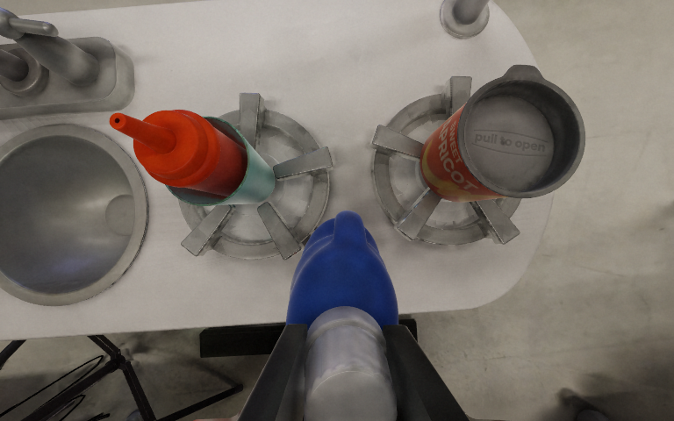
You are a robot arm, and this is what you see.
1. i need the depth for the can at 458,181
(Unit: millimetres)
131 millimetres
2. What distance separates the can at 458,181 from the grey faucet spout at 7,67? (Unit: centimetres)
34.9 centimetres
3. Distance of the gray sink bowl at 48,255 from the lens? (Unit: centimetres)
22.5 centimetres
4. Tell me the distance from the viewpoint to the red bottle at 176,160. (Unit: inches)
3.5 inches
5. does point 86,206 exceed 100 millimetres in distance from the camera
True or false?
True
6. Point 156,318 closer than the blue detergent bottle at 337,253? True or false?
False
